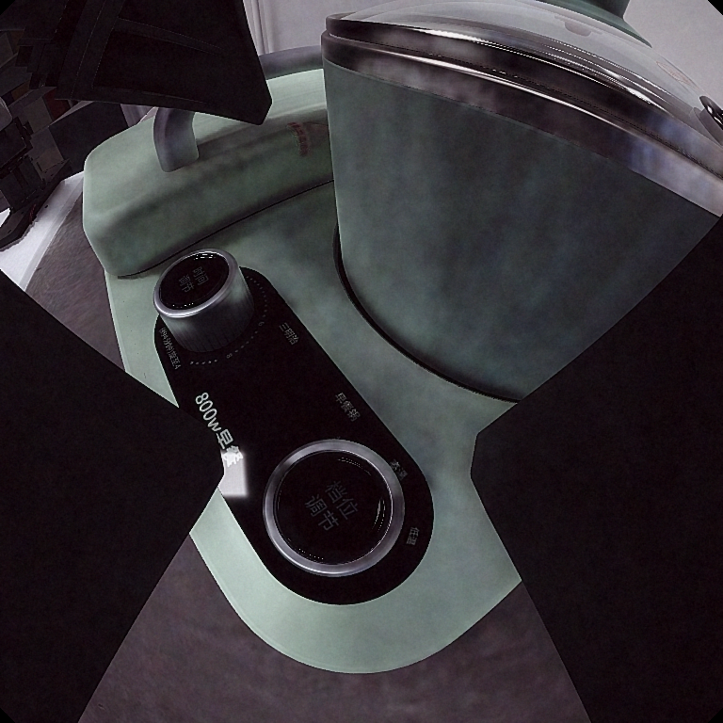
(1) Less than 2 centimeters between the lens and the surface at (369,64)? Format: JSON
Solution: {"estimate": false}
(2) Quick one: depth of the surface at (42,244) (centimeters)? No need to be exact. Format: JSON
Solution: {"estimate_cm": 25}
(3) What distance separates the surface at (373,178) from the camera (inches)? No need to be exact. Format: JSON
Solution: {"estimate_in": 3}
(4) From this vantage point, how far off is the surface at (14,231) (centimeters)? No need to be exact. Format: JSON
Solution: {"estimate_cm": 25}
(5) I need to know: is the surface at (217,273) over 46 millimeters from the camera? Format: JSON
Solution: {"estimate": true}
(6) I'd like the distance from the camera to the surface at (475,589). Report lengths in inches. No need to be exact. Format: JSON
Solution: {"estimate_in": 3}
